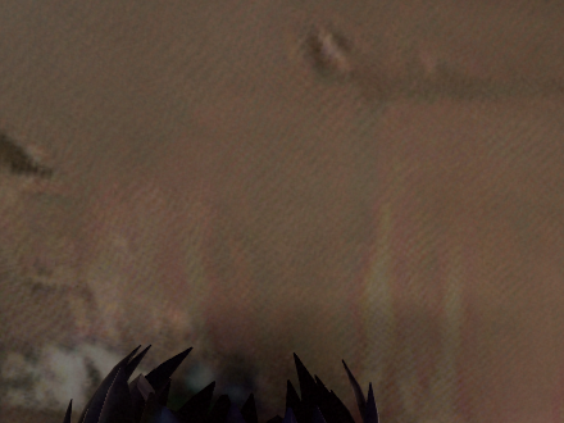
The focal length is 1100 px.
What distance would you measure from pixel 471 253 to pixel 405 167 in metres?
0.022

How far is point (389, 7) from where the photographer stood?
200 mm

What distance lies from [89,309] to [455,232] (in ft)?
0.241

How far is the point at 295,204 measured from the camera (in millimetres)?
211

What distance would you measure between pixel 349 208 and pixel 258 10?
0.041 meters

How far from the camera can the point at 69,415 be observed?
0.190 m

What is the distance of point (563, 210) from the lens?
20.9cm

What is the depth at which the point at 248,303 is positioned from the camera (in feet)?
0.713

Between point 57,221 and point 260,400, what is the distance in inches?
2.13

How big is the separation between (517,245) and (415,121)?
0.032m

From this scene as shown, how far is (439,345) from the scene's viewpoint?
0.219 meters

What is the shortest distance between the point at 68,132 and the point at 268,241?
0.141 feet

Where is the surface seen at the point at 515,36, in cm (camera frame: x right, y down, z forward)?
(4.3, -3.2, 20.0)

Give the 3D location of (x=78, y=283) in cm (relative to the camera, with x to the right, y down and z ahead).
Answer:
(-4.0, 1.4, 21.7)

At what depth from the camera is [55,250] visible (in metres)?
0.215

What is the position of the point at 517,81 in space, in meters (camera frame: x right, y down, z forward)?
(0.044, -0.024, 0.203)

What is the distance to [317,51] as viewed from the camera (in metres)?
0.202

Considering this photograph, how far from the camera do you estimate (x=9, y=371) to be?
224mm
